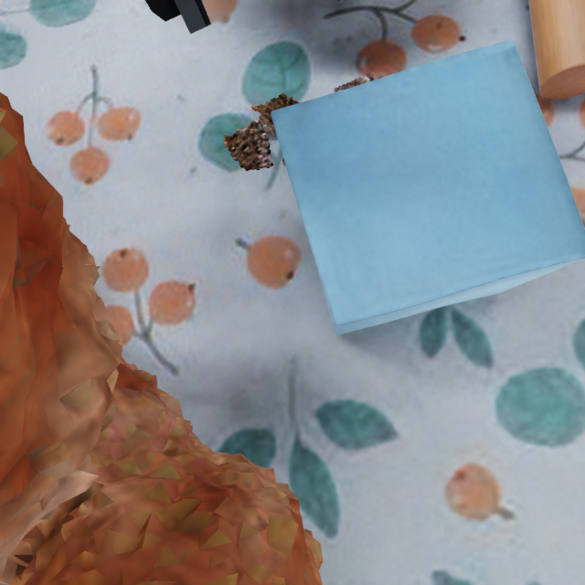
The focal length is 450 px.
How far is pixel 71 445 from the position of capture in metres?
0.070

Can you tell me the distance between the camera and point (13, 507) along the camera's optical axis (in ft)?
0.213

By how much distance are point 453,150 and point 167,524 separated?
0.123 metres

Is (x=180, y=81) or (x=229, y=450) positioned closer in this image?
(x=229, y=450)

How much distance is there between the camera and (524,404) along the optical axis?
0.614 feet

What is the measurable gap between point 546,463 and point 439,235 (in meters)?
0.116

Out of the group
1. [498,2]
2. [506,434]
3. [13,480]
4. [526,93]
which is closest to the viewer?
[13,480]

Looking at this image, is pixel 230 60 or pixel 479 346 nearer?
pixel 479 346

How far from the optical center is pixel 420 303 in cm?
12.9

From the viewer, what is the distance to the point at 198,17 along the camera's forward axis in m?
0.126

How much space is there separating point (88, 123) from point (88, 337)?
0.633 ft

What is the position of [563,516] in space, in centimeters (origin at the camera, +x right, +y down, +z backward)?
(10.7, 8.9, -18.0)

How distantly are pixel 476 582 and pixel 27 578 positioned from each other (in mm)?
164

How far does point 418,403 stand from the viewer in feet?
0.630

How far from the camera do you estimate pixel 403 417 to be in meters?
0.192

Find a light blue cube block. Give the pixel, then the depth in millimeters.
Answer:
(388, 231), 134 millimeters

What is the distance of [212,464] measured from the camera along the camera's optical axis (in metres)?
0.118

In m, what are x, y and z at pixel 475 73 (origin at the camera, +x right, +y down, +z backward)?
(0.055, -0.066, -0.137)
